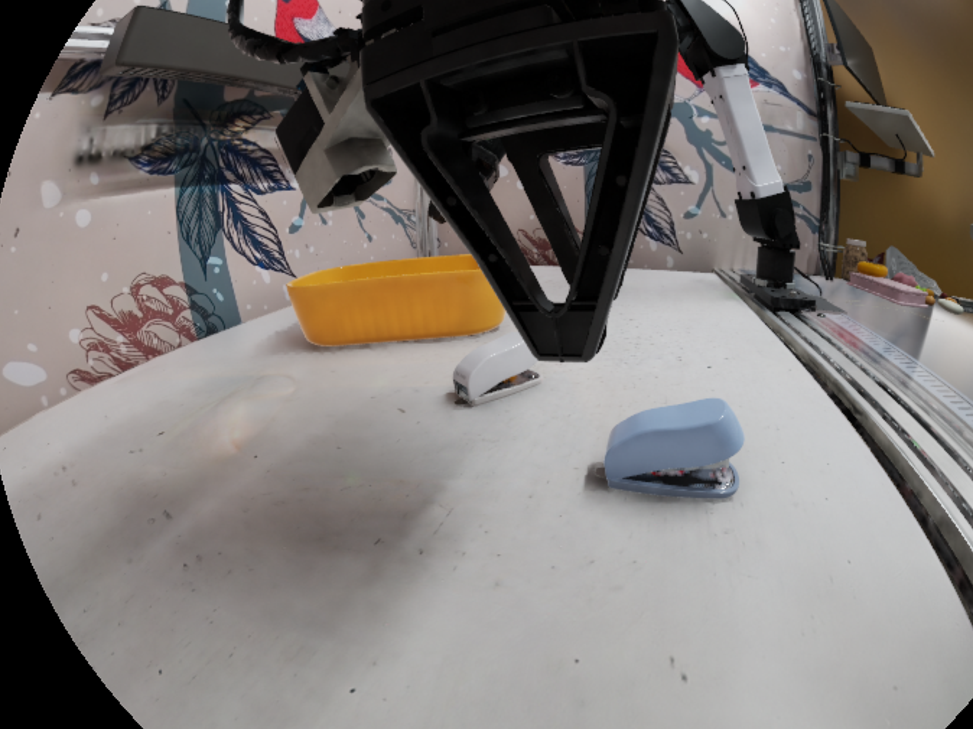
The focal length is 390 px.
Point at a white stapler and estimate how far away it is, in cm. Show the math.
Pixel: (504, 355)
Edges: (482, 345), (502, 398)
Apparent size = √((502 − 482)² + (398 − 345)²) = 57 px
Real size ≈ 3.7 cm
Depth = focal length × real size / apparent size = 390 × 3.7 / 57 = 25.3 cm
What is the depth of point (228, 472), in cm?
15.1
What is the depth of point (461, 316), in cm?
35.7
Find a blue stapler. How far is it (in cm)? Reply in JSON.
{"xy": [703, 438], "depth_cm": 14.0}
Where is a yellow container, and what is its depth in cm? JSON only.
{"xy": [360, 302], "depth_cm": 33.0}
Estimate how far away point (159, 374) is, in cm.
26.9
